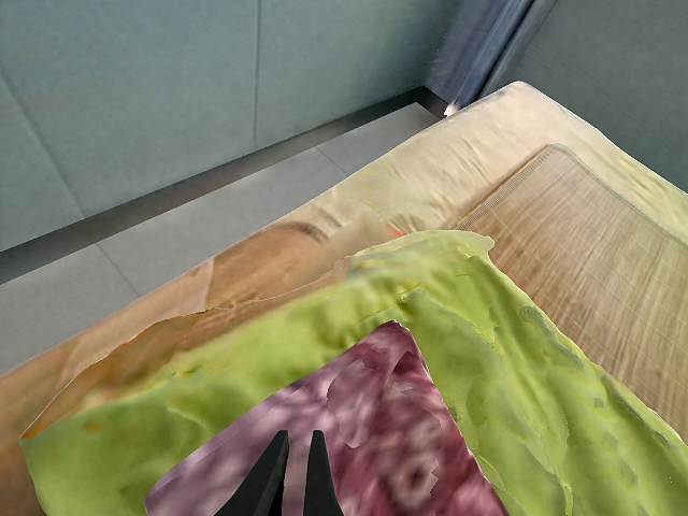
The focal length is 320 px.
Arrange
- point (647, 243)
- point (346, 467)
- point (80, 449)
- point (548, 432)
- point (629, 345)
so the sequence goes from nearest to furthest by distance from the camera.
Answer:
point (346, 467), point (80, 449), point (548, 432), point (629, 345), point (647, 243)

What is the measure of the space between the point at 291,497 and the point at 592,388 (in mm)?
253

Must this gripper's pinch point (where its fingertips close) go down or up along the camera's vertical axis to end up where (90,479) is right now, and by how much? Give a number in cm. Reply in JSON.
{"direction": "down", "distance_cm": 4.2}

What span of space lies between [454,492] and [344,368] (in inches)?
2.67

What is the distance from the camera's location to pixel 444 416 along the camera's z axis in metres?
0.150

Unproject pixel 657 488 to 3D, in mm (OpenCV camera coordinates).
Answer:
(209, 153, 216)

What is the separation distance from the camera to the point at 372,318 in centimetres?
22.9

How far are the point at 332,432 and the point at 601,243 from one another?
1.977ft

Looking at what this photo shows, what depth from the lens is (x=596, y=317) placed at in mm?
448

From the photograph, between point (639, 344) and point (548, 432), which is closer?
point (548, 432)

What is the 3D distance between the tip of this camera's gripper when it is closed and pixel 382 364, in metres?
0.053

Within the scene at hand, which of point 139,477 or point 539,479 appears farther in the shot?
point 539,479

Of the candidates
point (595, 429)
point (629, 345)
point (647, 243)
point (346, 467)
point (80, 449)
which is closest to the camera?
point (346, 467)

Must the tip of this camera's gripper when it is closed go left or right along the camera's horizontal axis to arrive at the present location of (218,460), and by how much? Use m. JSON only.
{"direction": "left", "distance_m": 0.030}

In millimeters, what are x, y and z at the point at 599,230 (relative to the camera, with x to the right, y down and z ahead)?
(440, -47, 560)

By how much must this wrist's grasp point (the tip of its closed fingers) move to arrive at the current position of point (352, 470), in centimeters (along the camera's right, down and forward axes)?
(1.9, 2.1, 1.7)

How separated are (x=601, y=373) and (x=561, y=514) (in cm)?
10.8

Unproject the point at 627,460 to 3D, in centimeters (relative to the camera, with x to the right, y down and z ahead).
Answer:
(19.5, 14.0, 22.4)

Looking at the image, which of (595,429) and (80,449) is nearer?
(80,449)

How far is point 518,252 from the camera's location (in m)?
0.469

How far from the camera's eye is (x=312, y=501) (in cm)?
8.0

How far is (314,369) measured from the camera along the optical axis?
0.682 feet

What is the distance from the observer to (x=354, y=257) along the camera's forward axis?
28.0cm

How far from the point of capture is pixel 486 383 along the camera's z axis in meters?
0.230

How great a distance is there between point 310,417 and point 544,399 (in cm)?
18.5

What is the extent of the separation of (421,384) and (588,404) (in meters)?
0.177

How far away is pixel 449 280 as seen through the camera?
25.2cm
